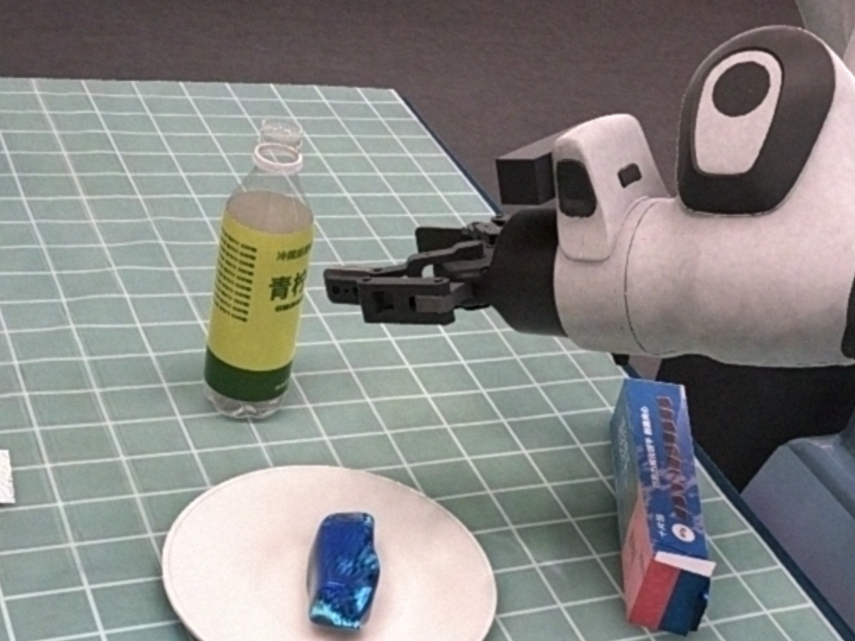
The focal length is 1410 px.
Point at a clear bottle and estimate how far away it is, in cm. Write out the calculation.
Pixel: (276, 254)
Endpoints: (243, 416), (281, 117)
Size in pixels = sqrt((281 - 243)^2 + (416 - 117)^2) = 301 px
Physical size ≈ 21.1 cm
Depth = focal length * physical size / size in pixels = 1410 * 21.1 / 301 = 98.8 cm
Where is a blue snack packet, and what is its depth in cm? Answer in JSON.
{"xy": [341, 541], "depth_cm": 86.4}
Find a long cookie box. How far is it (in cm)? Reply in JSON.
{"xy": [662, 431], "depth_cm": 102.4}
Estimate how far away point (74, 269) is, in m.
1.10
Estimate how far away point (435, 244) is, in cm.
92.1
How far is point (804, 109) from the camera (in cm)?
71.6
